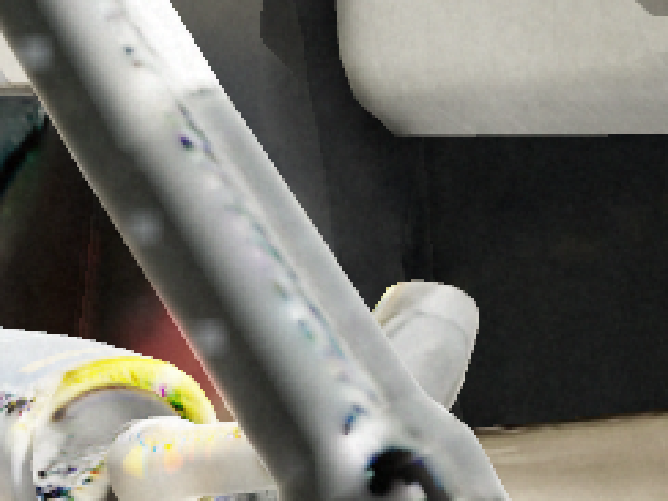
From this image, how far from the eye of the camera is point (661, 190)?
3.752ft

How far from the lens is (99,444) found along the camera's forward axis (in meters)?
0.513

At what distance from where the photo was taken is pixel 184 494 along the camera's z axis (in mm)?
507

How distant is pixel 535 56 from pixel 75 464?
46.6 centimetres

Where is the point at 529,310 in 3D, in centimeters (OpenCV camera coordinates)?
(5.3, 1.6, 112.6)

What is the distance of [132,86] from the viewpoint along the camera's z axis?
37.3 cm

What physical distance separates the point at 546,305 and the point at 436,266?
34mm

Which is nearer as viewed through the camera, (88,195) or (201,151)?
(201,151)

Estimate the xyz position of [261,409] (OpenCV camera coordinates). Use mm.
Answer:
(-6, 14, 370)

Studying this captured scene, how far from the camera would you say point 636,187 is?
44.94 inches

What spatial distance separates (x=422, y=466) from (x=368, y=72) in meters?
0.725

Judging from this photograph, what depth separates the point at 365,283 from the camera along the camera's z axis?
3.574 ft

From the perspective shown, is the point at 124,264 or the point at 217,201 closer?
the point at 217,201

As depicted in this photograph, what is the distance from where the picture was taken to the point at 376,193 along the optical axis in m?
1.099

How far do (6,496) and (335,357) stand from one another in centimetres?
15.5

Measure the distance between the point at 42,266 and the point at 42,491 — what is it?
5.05 inches

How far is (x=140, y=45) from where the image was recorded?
0.374m

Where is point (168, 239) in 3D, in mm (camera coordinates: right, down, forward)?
(-15, -1, 372)

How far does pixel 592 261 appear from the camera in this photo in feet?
3.723
